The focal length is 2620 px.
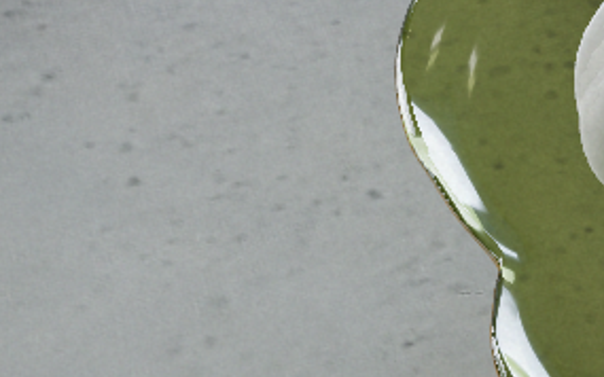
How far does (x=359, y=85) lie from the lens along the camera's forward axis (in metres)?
0.720

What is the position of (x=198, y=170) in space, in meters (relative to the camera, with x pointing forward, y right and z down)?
(0.691, -0.027, -0.005)

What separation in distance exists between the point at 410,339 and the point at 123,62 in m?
0.133

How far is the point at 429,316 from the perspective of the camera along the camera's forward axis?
2.133 ft

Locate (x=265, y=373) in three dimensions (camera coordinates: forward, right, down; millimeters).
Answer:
(634, -9, 45)

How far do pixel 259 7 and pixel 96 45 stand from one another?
0.049 m

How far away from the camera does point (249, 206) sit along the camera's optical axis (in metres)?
0.680

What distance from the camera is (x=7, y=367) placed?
2.078 ft

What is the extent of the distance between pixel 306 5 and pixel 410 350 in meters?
0.144

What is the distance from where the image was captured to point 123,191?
0.684 metres

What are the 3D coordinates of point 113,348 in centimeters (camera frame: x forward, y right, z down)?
(63.9, -4.6, 3.9)

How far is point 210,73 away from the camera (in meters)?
0.723

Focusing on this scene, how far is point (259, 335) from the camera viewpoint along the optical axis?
2.112ft

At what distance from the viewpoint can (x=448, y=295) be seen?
0.656m

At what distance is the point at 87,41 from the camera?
0.733 m

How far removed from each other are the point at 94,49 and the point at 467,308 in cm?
14.3
